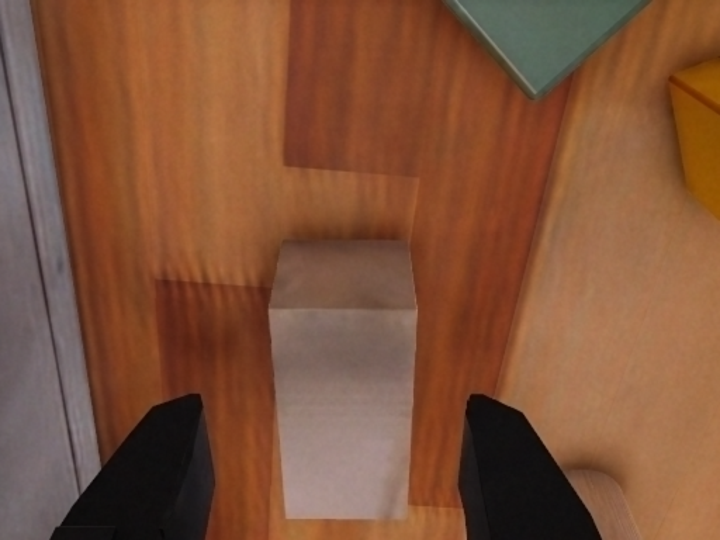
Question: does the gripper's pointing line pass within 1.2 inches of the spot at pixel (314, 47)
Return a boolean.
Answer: False

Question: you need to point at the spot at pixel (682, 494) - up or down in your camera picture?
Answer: Down.

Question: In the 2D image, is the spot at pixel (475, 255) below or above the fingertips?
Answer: Above.

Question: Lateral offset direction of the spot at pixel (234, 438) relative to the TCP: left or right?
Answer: Left.

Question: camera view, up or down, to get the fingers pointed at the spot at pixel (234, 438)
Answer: Down.

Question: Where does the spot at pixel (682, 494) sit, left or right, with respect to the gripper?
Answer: Right.

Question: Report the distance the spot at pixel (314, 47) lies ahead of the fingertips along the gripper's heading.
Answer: 1.3 inches.

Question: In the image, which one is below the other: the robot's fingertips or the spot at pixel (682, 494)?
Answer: The spot at pixel (682, 494).

